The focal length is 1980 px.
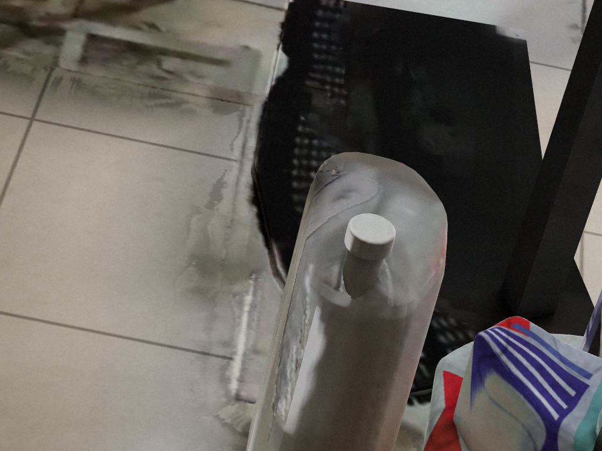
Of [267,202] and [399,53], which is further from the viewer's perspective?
[399,53]

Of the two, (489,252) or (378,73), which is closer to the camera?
(489,252)

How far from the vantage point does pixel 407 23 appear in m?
2.32

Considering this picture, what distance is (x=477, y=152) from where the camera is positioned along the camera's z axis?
84.71 inches

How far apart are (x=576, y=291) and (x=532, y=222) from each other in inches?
5.15

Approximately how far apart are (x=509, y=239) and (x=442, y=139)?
16.7cm

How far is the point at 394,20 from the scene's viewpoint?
91.28 inches

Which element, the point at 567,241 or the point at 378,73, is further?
the point at 378,73

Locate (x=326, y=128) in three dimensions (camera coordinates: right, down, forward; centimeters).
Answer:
(2.7, -10.4, 213.6)

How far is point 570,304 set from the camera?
198.6cm

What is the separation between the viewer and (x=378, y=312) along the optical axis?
1558mm

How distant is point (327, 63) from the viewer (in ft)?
7.31

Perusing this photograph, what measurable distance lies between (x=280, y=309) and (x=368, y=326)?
15.6 cm

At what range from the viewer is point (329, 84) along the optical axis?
219.9 centimetres

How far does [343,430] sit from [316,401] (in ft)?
0.11

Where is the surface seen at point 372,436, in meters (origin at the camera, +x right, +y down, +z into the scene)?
(0.058, 0.173, 1.619)

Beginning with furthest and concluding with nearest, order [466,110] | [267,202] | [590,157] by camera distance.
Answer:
[466,110] > [267,202] > [590,157]

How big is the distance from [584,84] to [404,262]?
0.32 metres

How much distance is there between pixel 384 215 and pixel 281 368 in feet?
0.50

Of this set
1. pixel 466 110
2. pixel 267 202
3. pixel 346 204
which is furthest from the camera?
pixel 466 110

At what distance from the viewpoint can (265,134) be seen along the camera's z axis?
2110 millimetres

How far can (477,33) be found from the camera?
7.639 feet

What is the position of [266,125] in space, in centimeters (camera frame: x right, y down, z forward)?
(-3.7, -10.7, 212.3)
